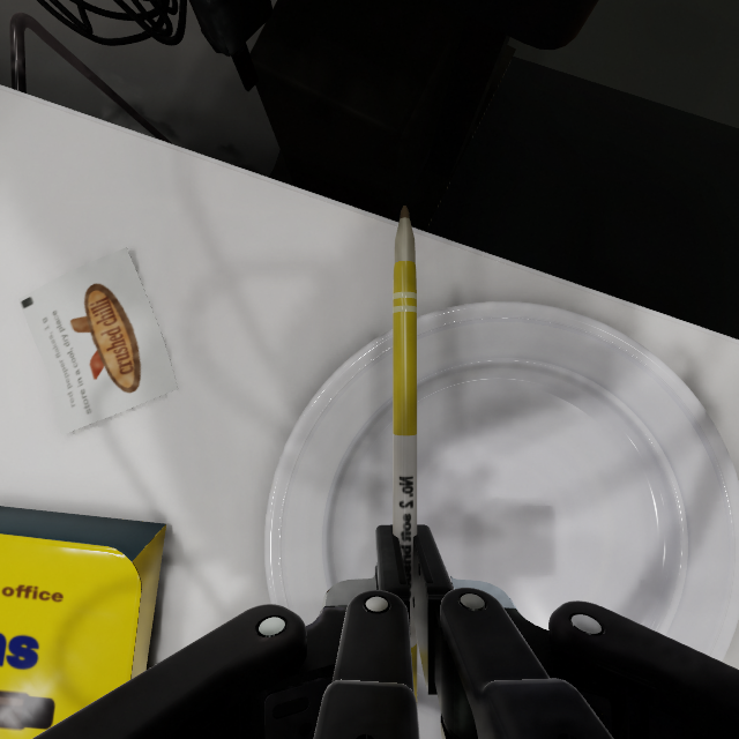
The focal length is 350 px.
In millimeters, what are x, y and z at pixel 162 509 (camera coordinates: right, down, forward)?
(-87, 59, 148)

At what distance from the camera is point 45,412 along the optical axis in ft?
0.490

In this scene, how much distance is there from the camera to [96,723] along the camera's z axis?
44 mm

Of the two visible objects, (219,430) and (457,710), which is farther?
(219,430)

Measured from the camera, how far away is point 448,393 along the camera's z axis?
0.147 m

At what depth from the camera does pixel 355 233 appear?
15.2cm

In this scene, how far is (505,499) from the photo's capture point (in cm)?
14.7

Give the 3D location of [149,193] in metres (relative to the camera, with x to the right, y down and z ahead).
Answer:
(-0.095, -0.076, 0.152)

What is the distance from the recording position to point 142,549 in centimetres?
13.4

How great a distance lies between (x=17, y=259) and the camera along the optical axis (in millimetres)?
151

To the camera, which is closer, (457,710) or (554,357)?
(457,710)

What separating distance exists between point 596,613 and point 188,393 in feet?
0.491

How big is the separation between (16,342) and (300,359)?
12.1 centimetres

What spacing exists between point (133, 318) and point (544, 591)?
0.207 meters

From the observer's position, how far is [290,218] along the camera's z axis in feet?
0.498

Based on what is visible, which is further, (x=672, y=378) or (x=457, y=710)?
(x=672, y=378)

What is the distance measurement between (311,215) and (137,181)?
0.250 feet
